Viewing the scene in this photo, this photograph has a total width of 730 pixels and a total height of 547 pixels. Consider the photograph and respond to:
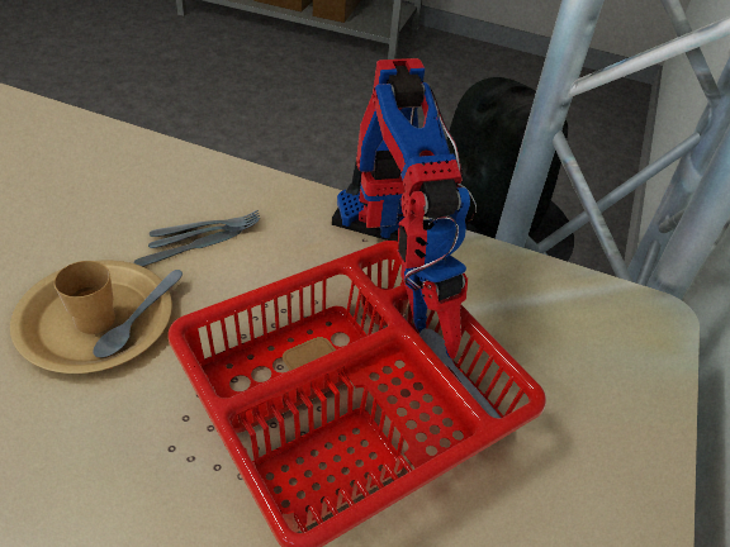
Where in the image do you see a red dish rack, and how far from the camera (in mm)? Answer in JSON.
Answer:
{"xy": [230, 414], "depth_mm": 594}

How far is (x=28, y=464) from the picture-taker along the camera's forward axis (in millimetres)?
618

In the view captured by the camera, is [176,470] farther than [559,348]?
No

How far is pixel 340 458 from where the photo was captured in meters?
0.643

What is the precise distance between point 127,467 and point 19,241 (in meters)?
0.367

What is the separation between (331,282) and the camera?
0.816 metres

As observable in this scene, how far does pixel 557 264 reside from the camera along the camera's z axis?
87.3 cm

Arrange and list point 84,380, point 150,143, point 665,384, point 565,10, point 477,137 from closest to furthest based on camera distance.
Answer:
point 84,380 → point 665,384 → point 565,10 → point 150,143 → point 477,137

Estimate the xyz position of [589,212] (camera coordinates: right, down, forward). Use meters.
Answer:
(0.325, -0.089, 0.926)

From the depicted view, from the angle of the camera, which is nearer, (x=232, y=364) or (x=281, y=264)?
(x=232, y=364)

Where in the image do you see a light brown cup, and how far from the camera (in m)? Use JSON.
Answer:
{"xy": [89, 291], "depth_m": 0.736}

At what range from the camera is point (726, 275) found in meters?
1.013

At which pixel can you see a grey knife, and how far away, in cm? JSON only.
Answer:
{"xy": [217, 237], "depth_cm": 85.6}

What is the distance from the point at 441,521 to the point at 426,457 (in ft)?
0.213

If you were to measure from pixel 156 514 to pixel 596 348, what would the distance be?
513mm

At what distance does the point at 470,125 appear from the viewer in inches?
43.28

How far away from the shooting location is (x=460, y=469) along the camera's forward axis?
2.114 ft

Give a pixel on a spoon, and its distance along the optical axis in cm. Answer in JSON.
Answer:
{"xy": [113, 337], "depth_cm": 72.1}

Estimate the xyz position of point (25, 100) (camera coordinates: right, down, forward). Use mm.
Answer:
(-537, -275, 1054)

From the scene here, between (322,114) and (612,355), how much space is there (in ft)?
6.293

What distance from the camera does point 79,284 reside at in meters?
0.727
